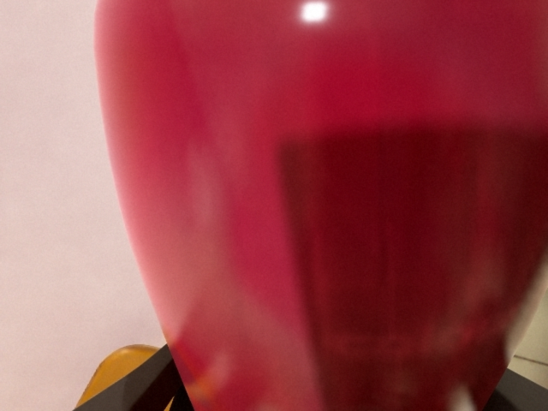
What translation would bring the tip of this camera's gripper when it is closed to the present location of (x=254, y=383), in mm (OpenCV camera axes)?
(-14, -20, -67)

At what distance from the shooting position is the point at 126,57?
3.0 cm

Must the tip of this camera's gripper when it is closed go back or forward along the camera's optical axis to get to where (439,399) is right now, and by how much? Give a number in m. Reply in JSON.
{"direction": "back", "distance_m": 0.070}

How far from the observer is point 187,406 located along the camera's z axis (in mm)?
88

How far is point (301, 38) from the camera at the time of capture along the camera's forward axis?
0.070 ft

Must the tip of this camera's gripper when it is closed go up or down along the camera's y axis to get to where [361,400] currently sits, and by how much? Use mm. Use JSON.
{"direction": "up", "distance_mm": 20}

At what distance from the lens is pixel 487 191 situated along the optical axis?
0.024m

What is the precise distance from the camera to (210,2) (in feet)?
0.076

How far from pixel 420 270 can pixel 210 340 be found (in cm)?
2.7

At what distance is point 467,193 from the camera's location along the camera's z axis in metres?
0.024

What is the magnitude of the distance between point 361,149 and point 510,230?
1.5 cm

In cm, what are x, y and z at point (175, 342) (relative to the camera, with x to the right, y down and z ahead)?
(-1.6, 2.2, 4.9)

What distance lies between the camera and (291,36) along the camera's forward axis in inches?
0.84

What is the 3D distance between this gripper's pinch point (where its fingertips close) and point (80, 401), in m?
0.402

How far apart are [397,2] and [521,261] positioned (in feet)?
0.082

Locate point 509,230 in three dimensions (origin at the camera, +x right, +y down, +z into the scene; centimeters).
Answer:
(2.0, 0.2, 2.6)

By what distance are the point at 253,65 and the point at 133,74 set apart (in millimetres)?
14

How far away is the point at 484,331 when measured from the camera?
30 millimetres

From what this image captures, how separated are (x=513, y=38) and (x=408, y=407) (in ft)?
0.123

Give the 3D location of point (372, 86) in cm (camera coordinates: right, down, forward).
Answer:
(0.7, -0.8, 2.1)

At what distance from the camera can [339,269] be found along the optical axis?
0.088ft
